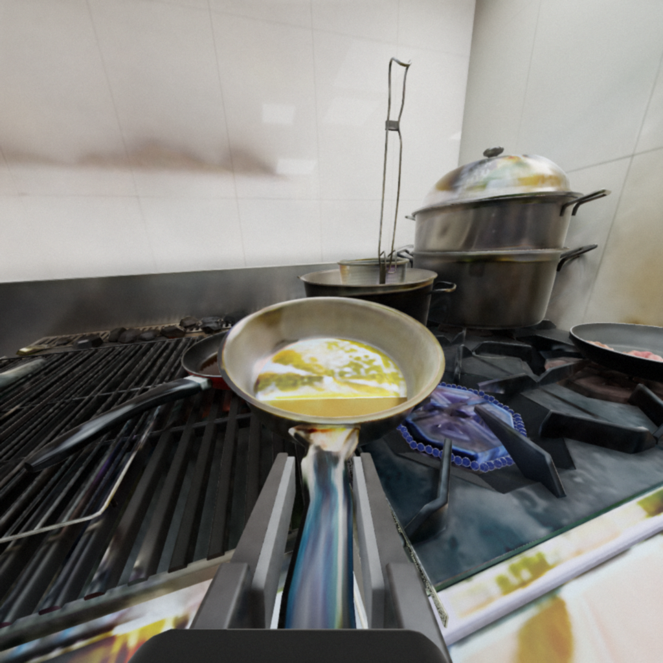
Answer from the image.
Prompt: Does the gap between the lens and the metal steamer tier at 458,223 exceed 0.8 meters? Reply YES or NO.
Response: NO

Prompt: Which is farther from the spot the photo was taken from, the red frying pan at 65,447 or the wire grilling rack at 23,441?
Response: the wire grilling rack

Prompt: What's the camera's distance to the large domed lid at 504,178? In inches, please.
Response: 17.8 inches

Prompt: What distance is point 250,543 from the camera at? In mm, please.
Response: 66 millimeters

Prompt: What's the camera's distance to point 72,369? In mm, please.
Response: 442 millimeters

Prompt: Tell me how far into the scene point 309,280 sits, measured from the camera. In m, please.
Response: 0.585 meters

